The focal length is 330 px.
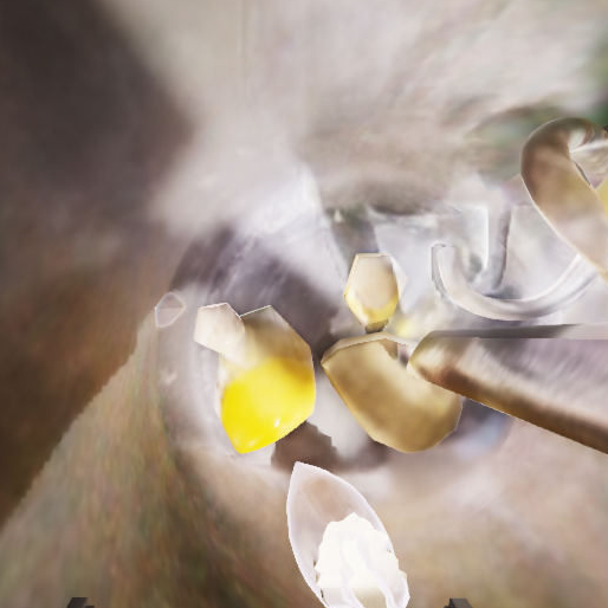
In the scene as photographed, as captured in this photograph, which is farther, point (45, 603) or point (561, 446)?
point (561, 446)

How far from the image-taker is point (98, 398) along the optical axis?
0.597 feet

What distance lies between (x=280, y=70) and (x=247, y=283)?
201 millimetres

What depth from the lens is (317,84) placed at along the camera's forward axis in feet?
0.785

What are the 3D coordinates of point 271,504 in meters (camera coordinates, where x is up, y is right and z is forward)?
(-0.207, -0.039, 0.346)

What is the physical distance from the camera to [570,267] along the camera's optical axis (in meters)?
0.319

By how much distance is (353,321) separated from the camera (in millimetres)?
371

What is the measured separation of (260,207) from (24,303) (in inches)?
10.74

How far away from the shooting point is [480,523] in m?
0.382

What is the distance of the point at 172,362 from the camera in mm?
322

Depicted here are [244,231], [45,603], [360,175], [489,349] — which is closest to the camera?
[45,603]

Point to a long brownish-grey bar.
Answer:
[545, 373]

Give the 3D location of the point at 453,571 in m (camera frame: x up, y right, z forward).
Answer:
(-0.264, 0.140, 0.362)

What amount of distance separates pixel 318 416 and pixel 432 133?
31.0 centimetres

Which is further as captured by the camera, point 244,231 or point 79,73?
point 244,231

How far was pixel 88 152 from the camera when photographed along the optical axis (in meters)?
0.117

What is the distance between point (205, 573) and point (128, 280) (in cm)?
22.7

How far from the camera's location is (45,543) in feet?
0.407
